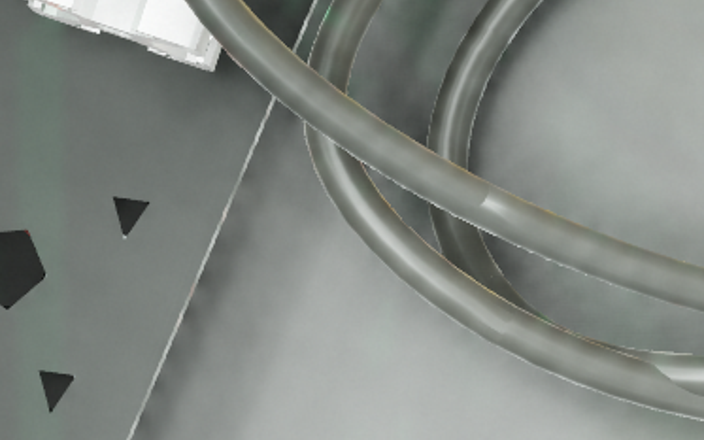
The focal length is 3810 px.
### How far does the camera sit from the spot at <572, 255>, in millimeters?
Around 474mm

### How far are the spot at <640, 365> and the spot at <574, 59> from each other, in millimeters?
Around 54mm

### What depth would a depth sensor at the camera report for the spot at <323, 242>, in millimeters?
Around 522mm

### What's the camera's distance to the spot at <695, 221>, in millimeters?
Around 520mm

### Distance of the spot at <110, 380> relative to the spot at <695, 221>, in millimeters?
Around 83mm

### distance camera the spot at <640, 365>
(in millimeters)
Around 488mm

### How far does the camera sit from the spot at <110, 380>, in millimeters?
Around 508mm

### Depth estimate for the spot at <378, 65>, please. (in millimeters)
Around 524mm

